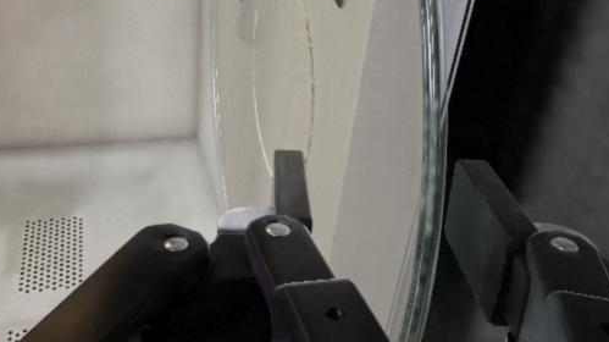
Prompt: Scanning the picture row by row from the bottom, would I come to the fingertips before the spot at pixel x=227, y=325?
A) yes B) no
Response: B)

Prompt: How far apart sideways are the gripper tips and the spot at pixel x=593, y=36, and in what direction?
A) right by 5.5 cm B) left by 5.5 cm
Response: A)

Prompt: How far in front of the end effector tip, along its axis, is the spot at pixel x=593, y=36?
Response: 1.4 cm.

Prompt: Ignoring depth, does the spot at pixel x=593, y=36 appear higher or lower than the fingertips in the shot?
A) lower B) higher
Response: B)

